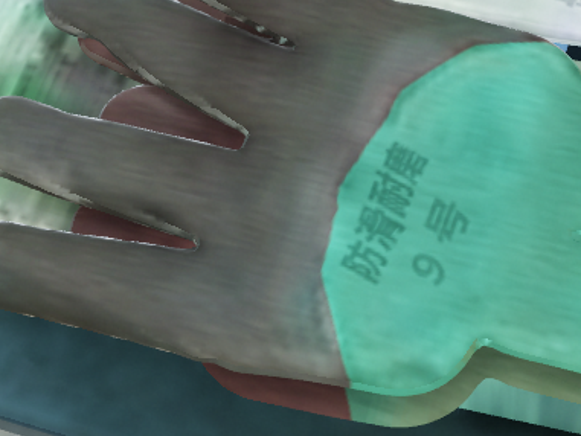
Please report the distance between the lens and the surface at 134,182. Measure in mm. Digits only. 368
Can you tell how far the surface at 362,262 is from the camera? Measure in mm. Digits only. 346
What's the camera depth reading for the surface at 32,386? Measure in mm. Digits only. 440
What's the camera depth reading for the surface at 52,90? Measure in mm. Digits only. 403
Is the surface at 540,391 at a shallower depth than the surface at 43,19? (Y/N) Y.
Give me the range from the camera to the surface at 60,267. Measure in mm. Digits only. 364
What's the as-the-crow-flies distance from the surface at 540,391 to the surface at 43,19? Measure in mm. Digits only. 192
